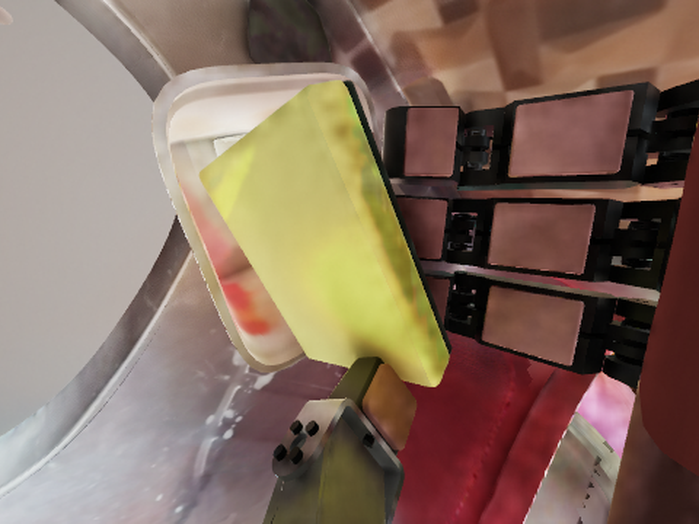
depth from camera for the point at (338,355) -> Somewhere near 12.6 centimetres.
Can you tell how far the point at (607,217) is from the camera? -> Estimated at 9.9 centimetres.
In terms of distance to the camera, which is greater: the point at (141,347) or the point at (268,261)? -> the point at (141,347)
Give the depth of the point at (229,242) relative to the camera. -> Around 22.3 centimetres.
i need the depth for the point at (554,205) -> The point at (554,205) sits about 10.2 centimetres away.
